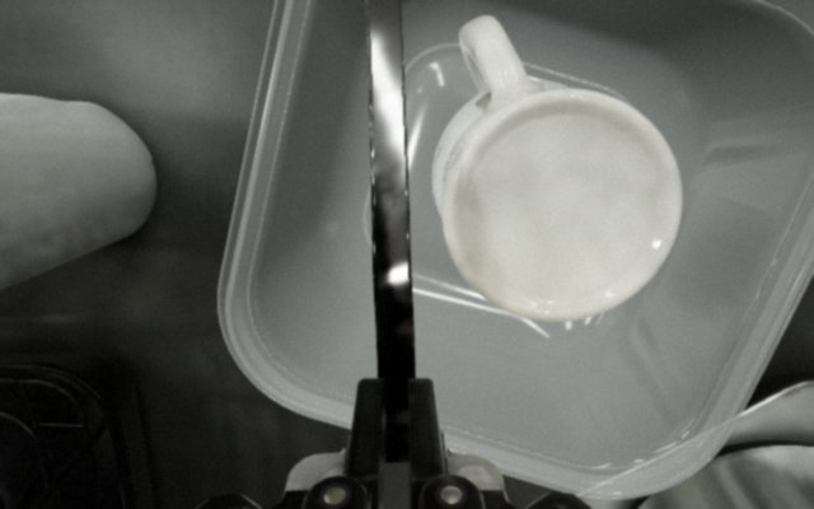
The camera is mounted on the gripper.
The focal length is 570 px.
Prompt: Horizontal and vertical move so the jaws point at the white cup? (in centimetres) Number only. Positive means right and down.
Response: (4.7, -5.3)

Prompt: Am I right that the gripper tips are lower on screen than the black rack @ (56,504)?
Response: no

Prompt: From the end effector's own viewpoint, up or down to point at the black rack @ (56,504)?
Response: down

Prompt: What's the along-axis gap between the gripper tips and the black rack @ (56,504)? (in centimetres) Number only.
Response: 4.9

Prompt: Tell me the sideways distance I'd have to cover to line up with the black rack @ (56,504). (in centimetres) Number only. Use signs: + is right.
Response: -13.7

